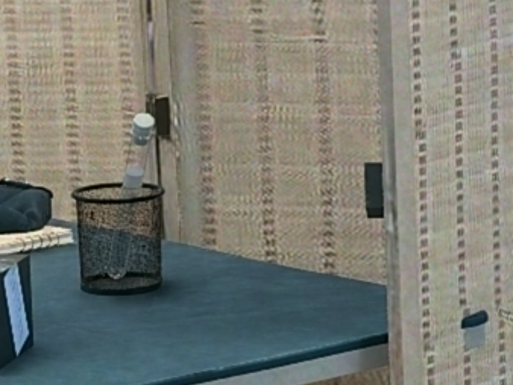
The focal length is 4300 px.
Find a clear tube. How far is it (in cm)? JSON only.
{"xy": [135, 158], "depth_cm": 411.0}
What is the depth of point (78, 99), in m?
4.990
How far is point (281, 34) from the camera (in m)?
4.404
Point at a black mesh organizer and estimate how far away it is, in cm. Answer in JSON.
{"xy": [123, 262], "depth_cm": 416.3}
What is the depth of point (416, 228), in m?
3.921
